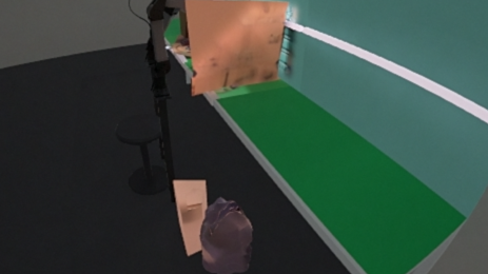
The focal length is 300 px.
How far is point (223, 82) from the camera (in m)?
1.411
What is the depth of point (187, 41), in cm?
210.2
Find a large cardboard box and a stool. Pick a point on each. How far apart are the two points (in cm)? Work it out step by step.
Large cardboard box: at (216, 43), depth ≈ 125.6 cm
Stool: at (151, 175), depth ≈ 187.3 cm
Gap in the image plane ≈ 87.6 cm
Depth gap = 187.3 − 125.6 = 61.7 cm
Straight-line distance = √(gap in the image plane² + depth gap²) = √(87.6² + 61.7²) = 107.1 cm
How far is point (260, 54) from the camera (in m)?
1.405
